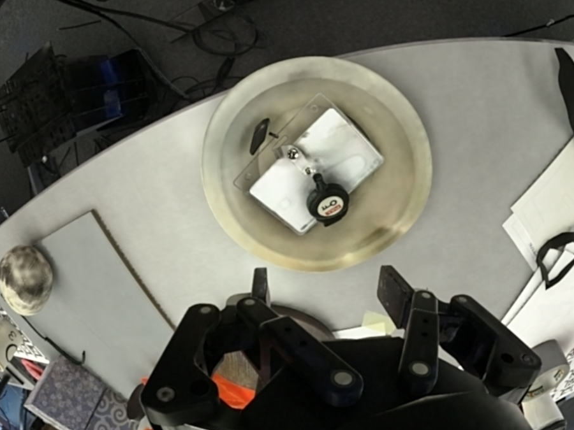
The paper sheets at (533, 220) sit on which side of the fingers, left or right? Tell me briefly.
Right, that's it.
The badge holder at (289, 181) sits on which side of the fingers, left or right? Tell me briefly.
Left, that's it.
The spot at (533, 109) sits on which side of the fingers, left or right? Tell me briefly.
Right, that's it.
The spot at (60, 225) sits on which side of the fingers, left or right? Tell me briefly.
Left, that's it.
The spot at (391, 248) sits on which side of the fingers, left or right? Tell me briefly.
Right, that's it.
In the wrist image, what vertical offset does the badge holder have from the end effector's pointing axis? Give it in centimeters. Tell me briefly.
Shift 5.1 cm up to line up.
Would moving the gripper 8 cm in its pointing direction leave it still before the paper sheets at (533, 220)? Reply YES or NO.
NO
Tell me whether the jaws would still fall short of the badge holder once pushed 2 cm along their axis. Reply YES or NO.
YES
